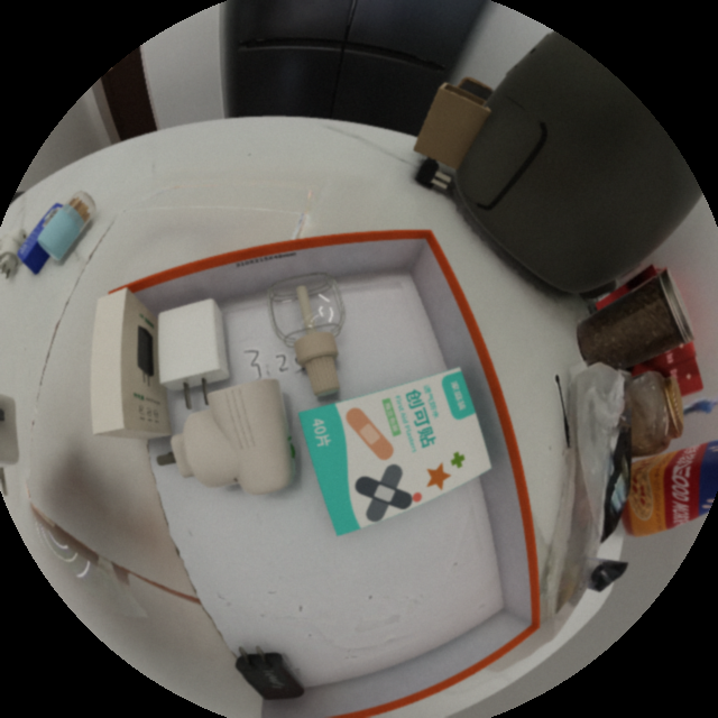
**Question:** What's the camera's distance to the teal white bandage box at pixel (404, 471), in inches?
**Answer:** 5.0

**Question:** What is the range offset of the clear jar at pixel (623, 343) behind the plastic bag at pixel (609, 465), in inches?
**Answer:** 1.0

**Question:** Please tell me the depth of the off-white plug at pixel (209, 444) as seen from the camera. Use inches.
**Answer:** 4.0

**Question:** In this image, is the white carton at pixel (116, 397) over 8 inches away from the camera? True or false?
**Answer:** False

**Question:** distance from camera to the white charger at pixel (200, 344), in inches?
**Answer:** 5.2

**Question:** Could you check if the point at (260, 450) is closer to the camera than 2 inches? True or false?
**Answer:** False

